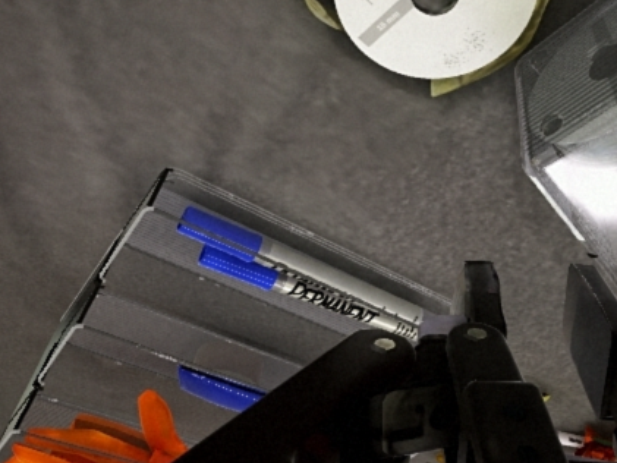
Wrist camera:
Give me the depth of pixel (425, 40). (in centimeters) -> 24.8
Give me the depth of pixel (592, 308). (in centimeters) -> 13.7
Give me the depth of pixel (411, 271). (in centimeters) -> 40.3
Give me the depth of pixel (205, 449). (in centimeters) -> 9.3
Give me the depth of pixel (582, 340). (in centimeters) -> 14.4
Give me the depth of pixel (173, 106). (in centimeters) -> 32.1
